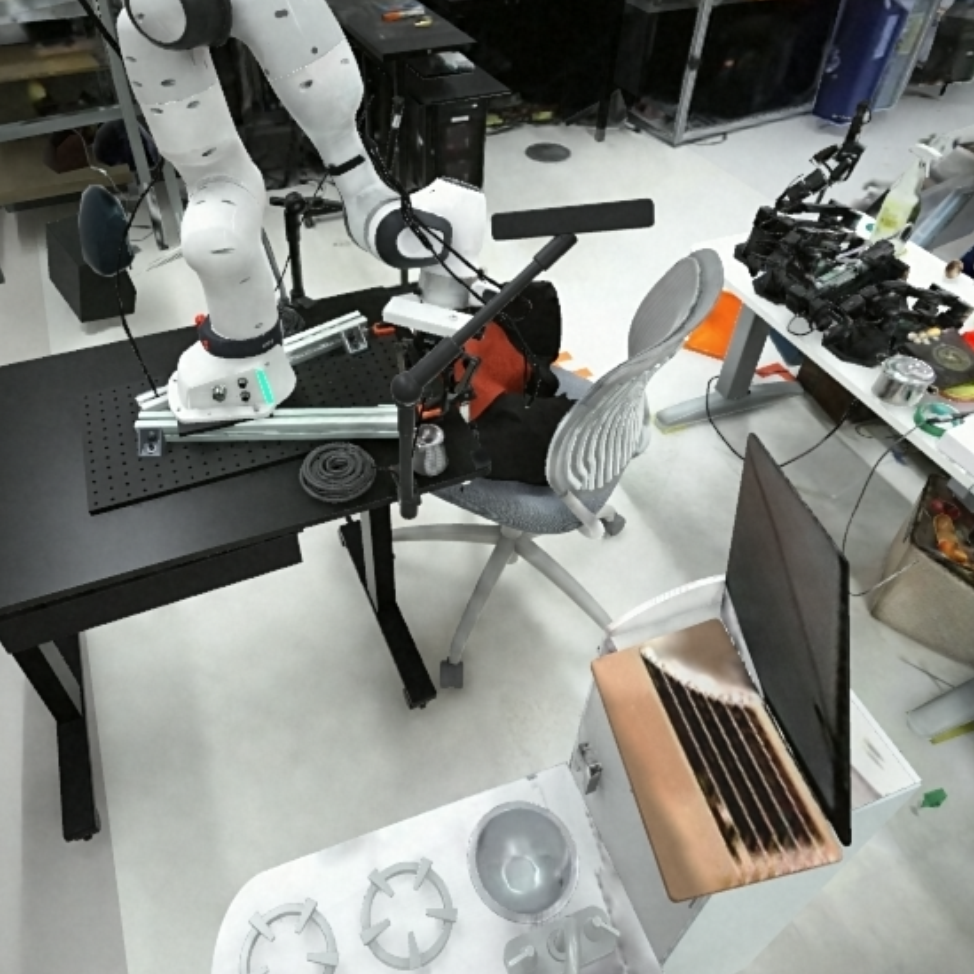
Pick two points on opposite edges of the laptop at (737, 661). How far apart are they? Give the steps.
True size ≈ 28.7 cm
Opposite edges: (599, 696), (849, 634)
Size in pixels = √((849 − 599)² + (696 − 634)²) = 258 px
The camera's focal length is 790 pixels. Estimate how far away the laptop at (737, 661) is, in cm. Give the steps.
Distance from the camera = focal length × true size / size in pixels = 790 × 28.7 / 258 = 87.9 cm
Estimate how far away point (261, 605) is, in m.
2.05
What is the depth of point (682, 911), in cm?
96.8
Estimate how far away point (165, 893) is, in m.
1.55
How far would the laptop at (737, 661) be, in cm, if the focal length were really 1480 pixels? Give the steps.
Distance from the camera = focal length × true size / size in pixels = 1480 × 28.7 / 258 = 164.6 cm
